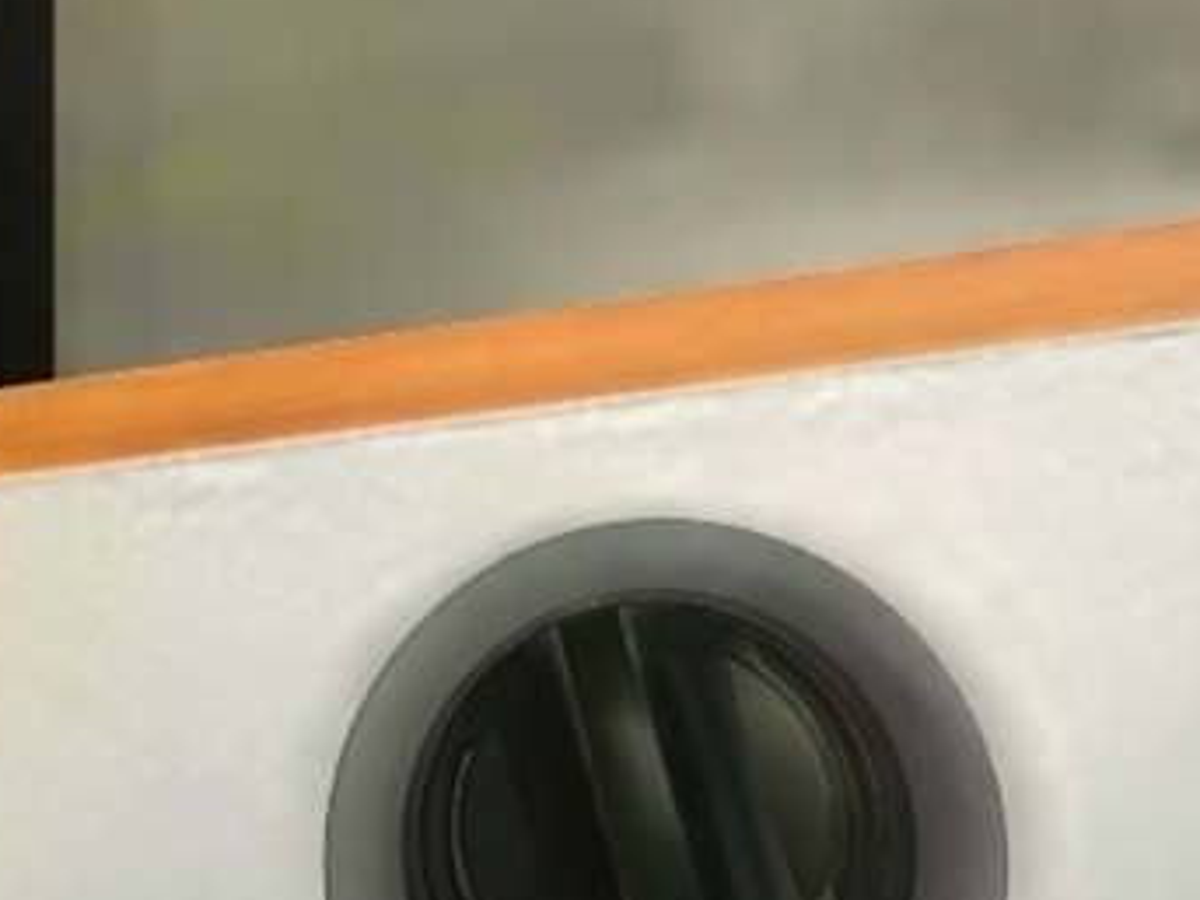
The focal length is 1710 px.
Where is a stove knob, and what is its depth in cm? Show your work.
Position in the image: (694, 768)
Endpoints: (402, 849), (916, 849)
Apparent size = 916 - 402 = 514 px
Real size ~ 3.5 cm
Depth = focal length * real size / apparent size = 1710 * 3.5 / 514 = 11.6 cm
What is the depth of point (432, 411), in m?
0.15
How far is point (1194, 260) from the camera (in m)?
0.15
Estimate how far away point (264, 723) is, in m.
0.13
